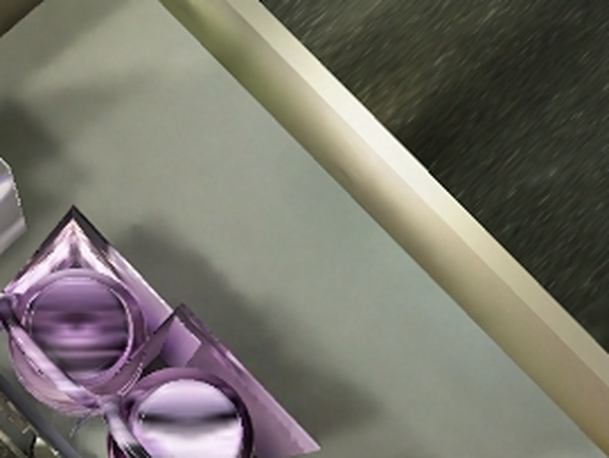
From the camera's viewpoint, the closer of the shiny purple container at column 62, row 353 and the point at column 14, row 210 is the shiny purple container at column 62, row 353.
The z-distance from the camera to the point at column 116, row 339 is 0.59 m.
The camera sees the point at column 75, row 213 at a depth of 0.61 m.
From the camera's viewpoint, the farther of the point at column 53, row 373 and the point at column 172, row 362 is the point at column 172, row 362.
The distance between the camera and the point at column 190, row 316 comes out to 0.57 m.
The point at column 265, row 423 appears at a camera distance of 0.63 m.
